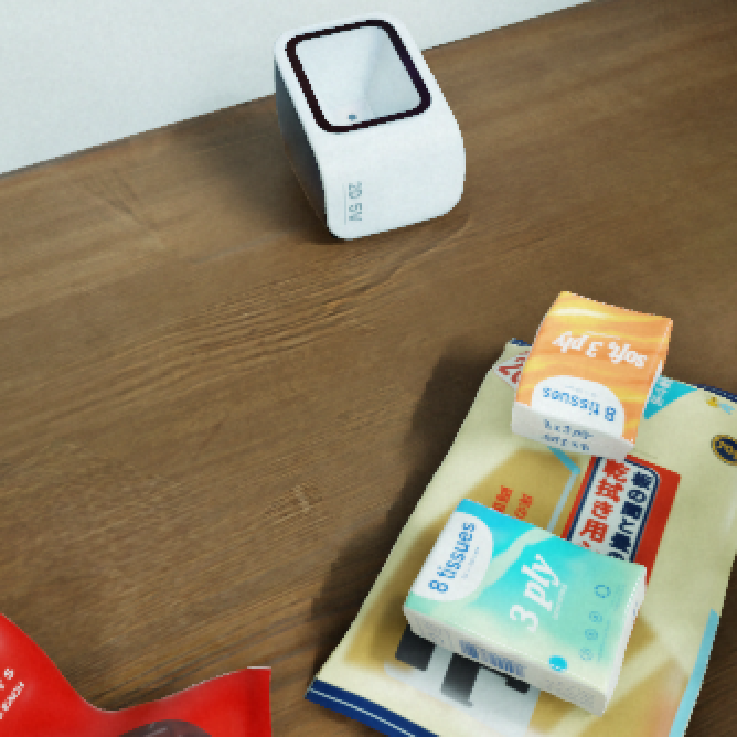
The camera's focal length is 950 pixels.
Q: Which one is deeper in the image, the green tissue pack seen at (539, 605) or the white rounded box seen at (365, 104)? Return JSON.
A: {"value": "white rounded box"}
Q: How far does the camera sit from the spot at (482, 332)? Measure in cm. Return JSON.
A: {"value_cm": 52.0}
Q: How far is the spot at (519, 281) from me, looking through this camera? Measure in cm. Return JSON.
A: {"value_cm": 54.7}
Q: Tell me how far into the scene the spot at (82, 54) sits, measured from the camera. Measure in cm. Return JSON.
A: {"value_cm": 60.0}
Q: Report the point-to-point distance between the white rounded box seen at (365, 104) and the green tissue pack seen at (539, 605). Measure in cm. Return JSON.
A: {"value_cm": 35.6}
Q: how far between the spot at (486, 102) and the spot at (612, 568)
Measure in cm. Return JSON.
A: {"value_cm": 40.9}
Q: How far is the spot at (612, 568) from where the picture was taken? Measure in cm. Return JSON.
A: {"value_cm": 36.2}
